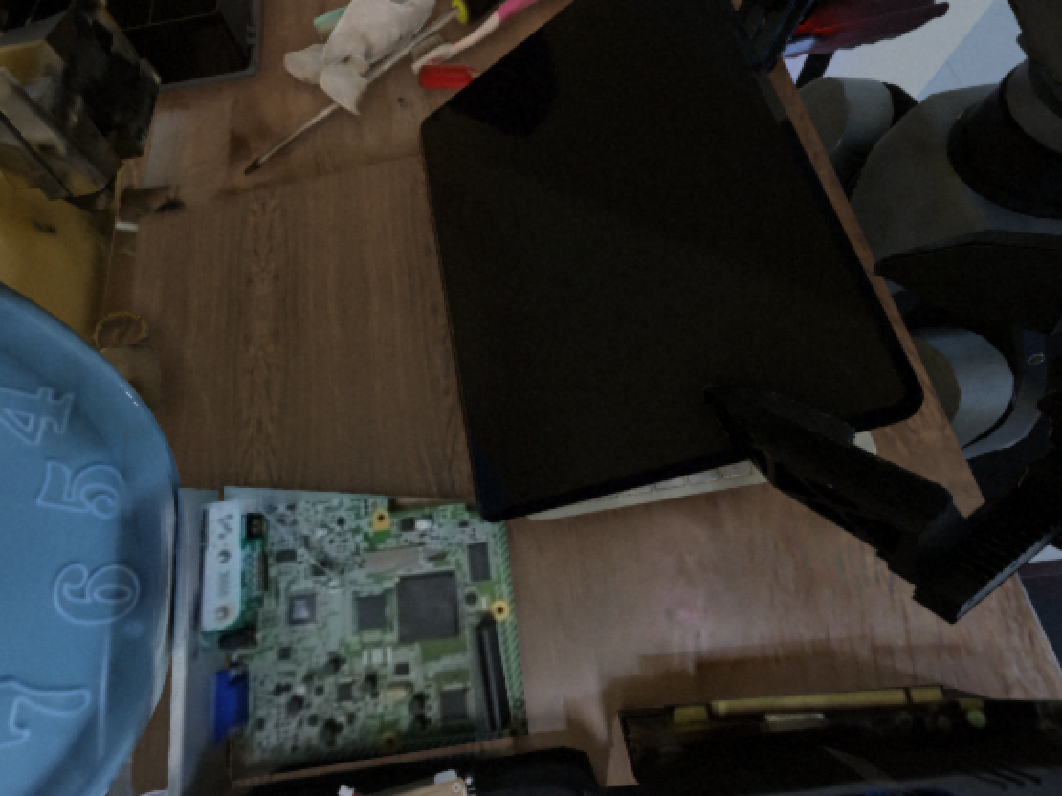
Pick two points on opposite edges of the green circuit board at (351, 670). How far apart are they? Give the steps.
Actual size ≈ 15.7 cm
Edges: (172, 664), (521, 677)
Size in pixels = √((521 - 172)² + (677 - 664)²) = 349 px
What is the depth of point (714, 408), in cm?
16.9
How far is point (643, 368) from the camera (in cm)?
18.8
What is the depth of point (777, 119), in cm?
17.9
